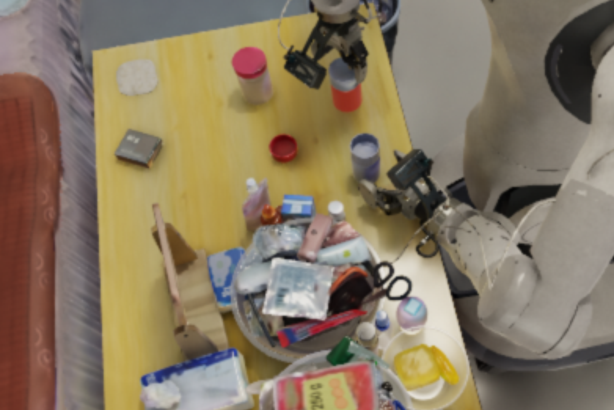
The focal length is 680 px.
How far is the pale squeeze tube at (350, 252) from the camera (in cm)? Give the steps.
True span ~ 7.2 cm
Opposite edges: (326, 260), (367, 247)
Span in pixels = sqrt((367 - 326)**2 + (260 - 247)**2) = 43 px
Depth = focal length * true span / span in pixels = 680 * 7.2 / 43 = 113.9 cm
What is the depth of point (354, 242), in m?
1.138
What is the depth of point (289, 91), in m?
1.368
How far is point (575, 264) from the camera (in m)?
0.773
